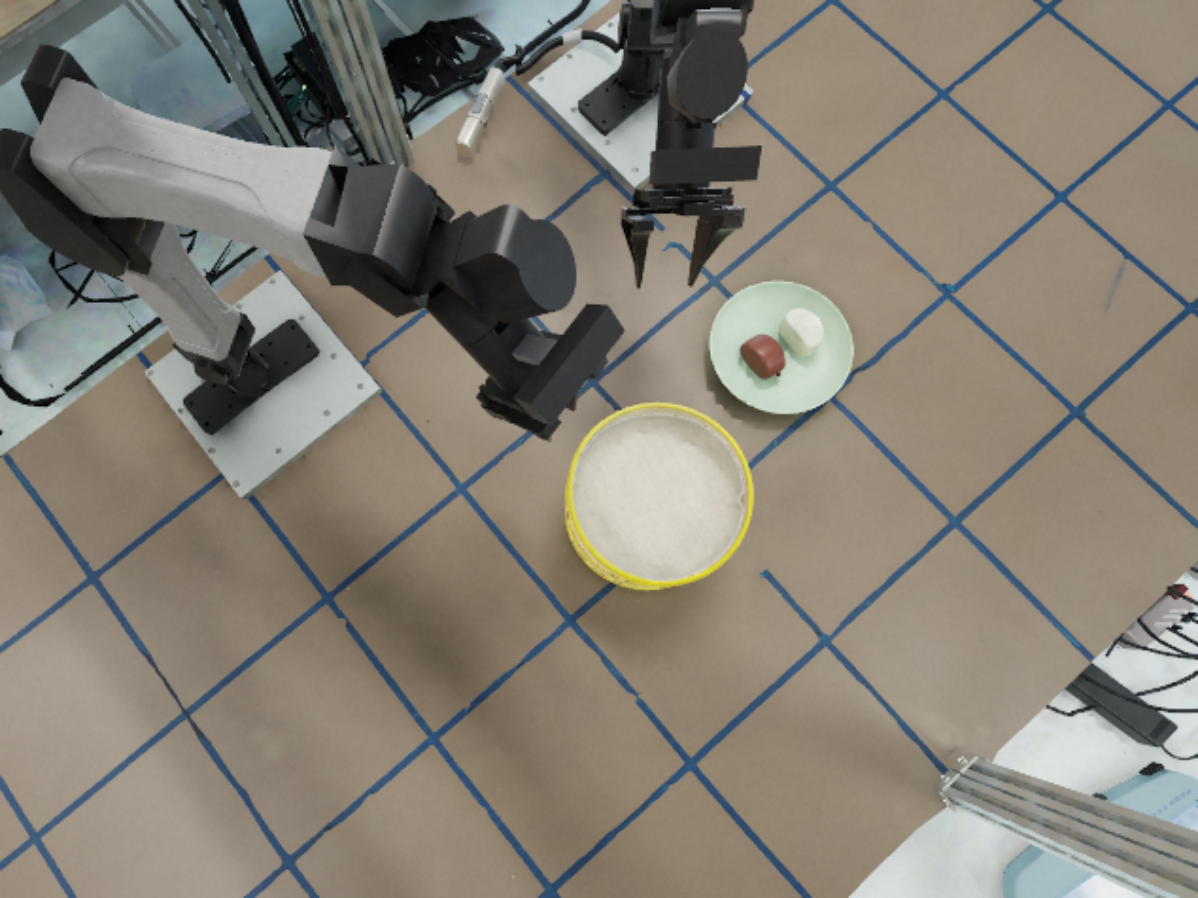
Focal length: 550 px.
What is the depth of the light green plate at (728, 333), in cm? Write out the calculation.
Actual size: about 19.6 cm
Opposite edges: (710, 347), (854, 347)
Apparent size = 854 - 710 = 144 px
Distance = focal length * actual size / apparent size = 550 * 19.6 / 144 = 74.9 cm
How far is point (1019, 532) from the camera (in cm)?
75.4
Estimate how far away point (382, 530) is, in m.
0.780
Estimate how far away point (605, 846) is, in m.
0.706
